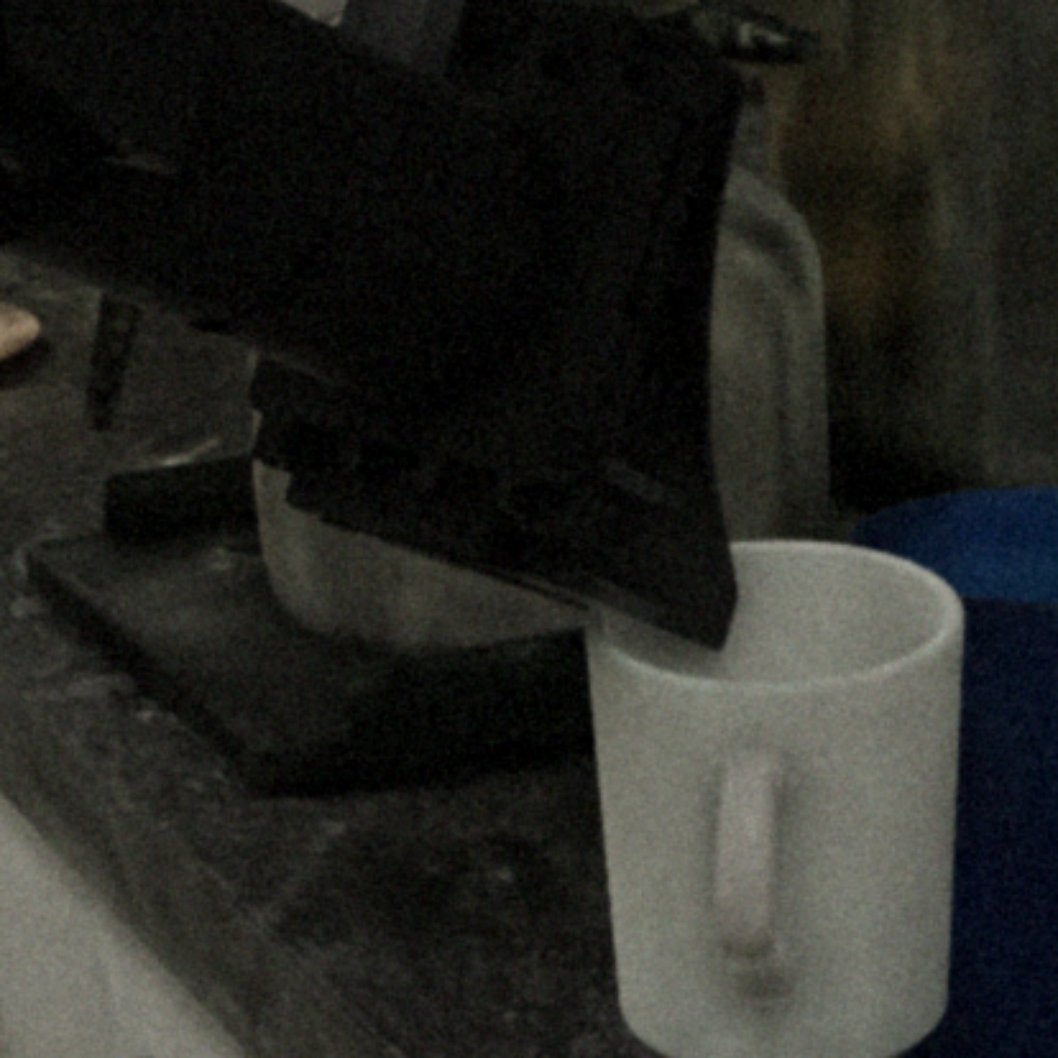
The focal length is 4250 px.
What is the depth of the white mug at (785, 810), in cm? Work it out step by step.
Physical size ≈ 6.7 cm
Opposite edges: (603, 810), (955, 810)
Apparent size = 955 − 603 = 352 px
Distance from the camera = focal length × physical size ÷ apparent size = 4250 × 6.7 ÷ 352 = 80.9 cm
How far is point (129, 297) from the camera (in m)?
0.707
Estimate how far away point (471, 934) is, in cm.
100.0
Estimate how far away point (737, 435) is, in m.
1.154
